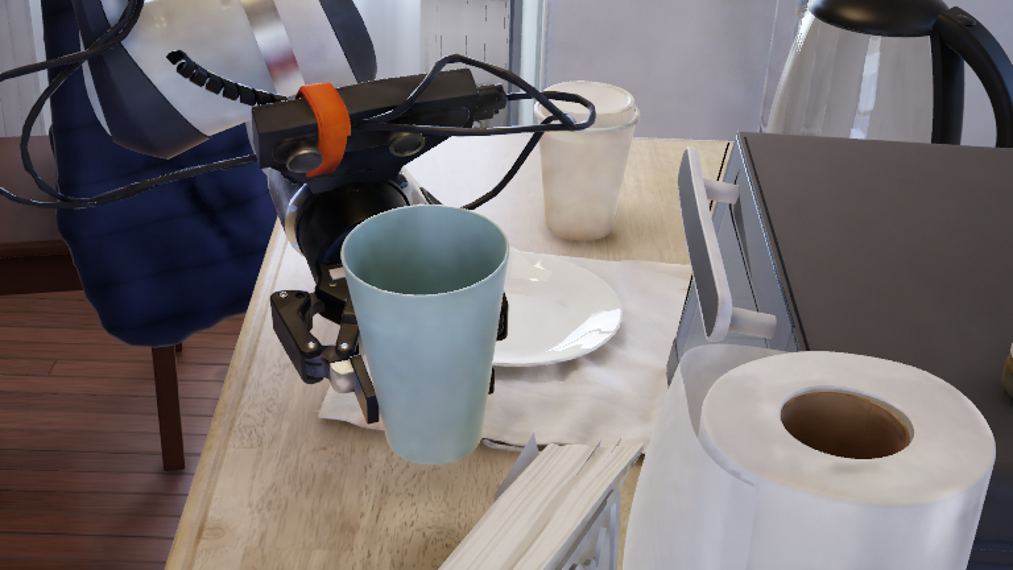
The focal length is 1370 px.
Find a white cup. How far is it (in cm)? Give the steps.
Location: (591, 188)
Edges: (543, 188), (622, 182)
Apparent span = √((622 − 543)² + (188 − 182)²) = 79 px
Physical span ≈ 6.7 cm
Distance = focal length × physical span ÷ apparent span = 1370 × 6.7 ÷ 79 = 116.2 cm
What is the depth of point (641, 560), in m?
0.50
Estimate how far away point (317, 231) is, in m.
0.86
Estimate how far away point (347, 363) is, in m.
0.79
